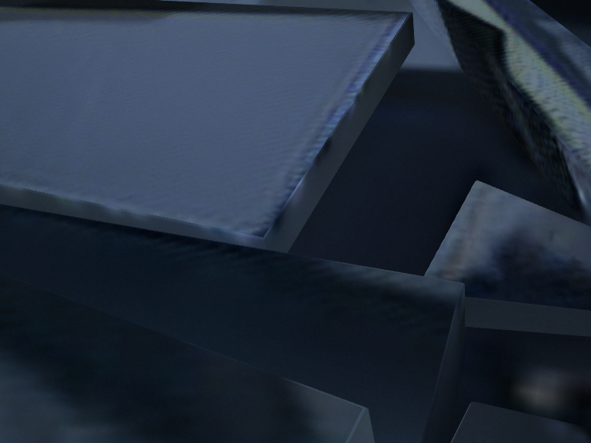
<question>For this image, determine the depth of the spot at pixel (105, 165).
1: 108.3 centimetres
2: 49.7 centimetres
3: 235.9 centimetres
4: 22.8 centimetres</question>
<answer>4</answer>
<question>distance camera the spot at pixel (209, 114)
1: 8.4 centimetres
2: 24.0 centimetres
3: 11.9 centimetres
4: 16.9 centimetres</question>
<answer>2</answer>
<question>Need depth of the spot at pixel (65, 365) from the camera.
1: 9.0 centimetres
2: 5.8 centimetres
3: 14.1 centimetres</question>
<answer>3</answer>
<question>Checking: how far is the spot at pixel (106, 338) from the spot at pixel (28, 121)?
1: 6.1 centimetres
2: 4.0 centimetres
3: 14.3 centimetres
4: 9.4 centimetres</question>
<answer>3</answer>
